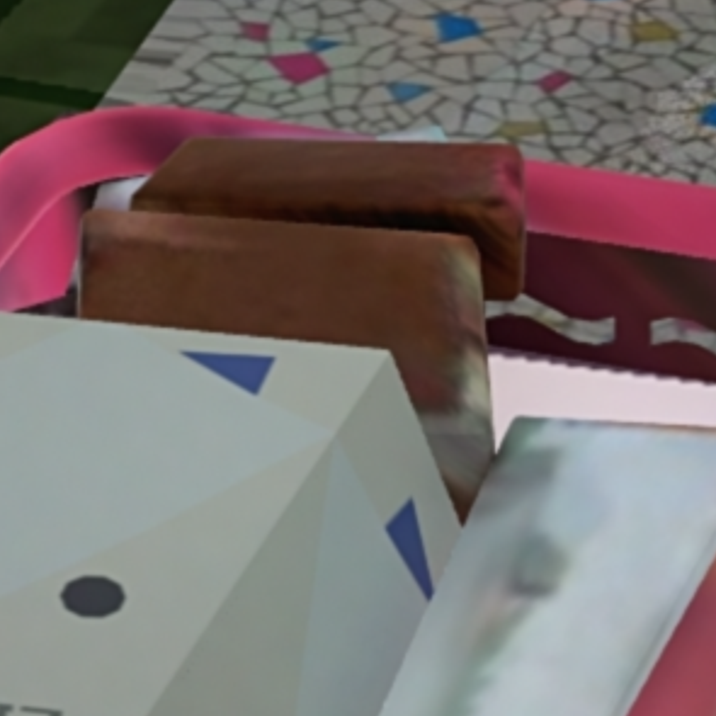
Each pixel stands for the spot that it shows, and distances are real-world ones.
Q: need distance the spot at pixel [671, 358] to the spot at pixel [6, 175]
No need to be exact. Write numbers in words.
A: Twelve centimetres.
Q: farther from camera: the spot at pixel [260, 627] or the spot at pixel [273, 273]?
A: The spot at pixel [273, 273].
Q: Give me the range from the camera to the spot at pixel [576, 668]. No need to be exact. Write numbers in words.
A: Forty-six centimetres.
